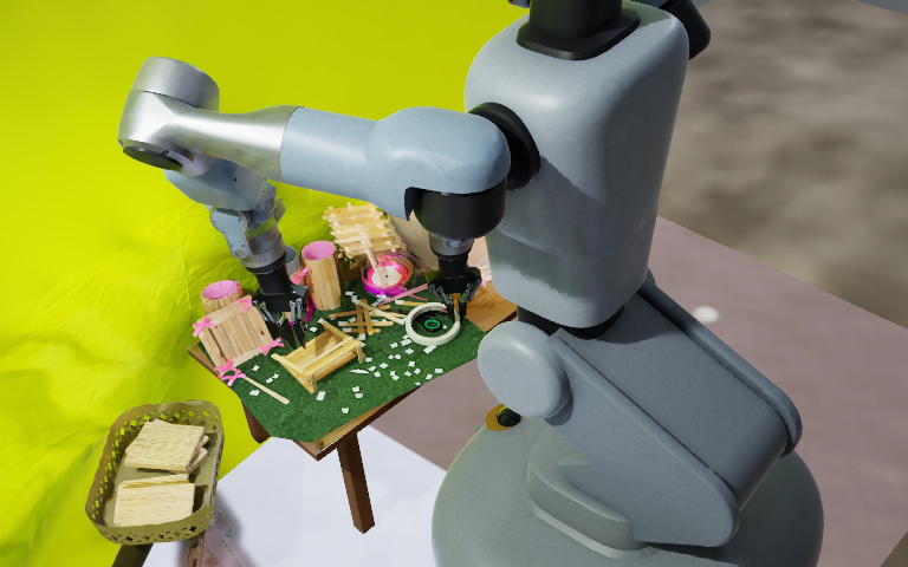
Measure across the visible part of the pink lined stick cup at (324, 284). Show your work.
Actual span ≈ 12.8 cm
Opposite edges: (316, 241), (329, 309)
Span in pixels = sqrt((329 - 316)^2 + (309 - 241)^2) = 69 px
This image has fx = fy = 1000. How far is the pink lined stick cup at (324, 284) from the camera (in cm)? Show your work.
Depth = focal length * actual span / span in pixels = 1000 * 12.8 / 69 = 185.5 cm
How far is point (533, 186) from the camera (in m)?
1.129
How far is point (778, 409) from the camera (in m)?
1.372
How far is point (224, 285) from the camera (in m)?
1.768
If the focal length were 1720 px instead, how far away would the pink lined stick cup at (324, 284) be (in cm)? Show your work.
Depth = focal length * actual span / span in pixels = 1720 * 12.8 / 69 = 319.1 cm
